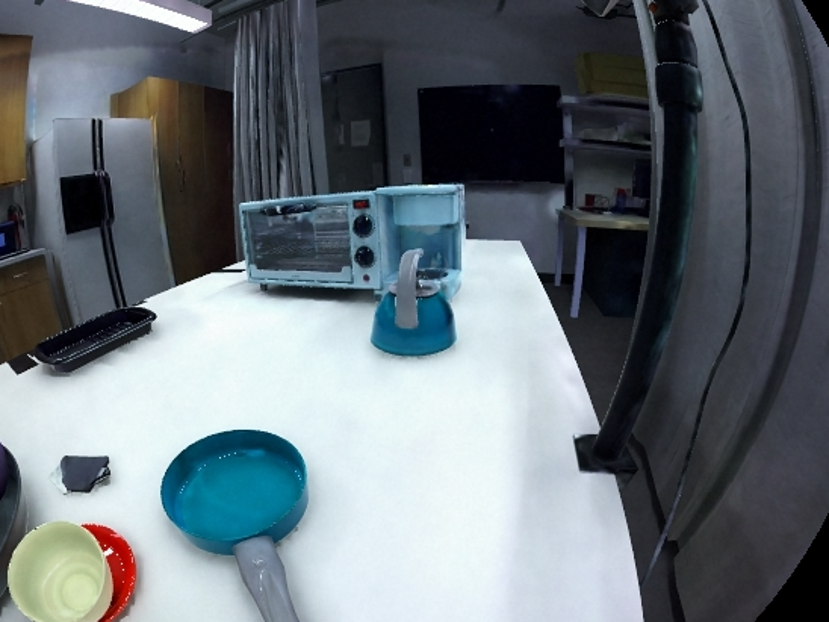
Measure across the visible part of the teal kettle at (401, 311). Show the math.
Real span ≈ 10.5 cm
Opposite edges: (372, 327), (441, 292)
Apparent span = √((441 - 372)² + (327 - 292)²) = 77 px
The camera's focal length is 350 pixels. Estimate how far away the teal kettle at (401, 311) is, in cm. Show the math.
Depth = focal length · real span / apparent span = 350 · 10.5 / 77 = 47.7 cm
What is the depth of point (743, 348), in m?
0.476
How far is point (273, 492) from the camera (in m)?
0.230
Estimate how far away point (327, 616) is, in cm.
13.4
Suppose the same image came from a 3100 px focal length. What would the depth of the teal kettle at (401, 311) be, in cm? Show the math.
Depth = focal length · real span / apparent span = 3100 · 10.5 / 77 = 422.7 cm
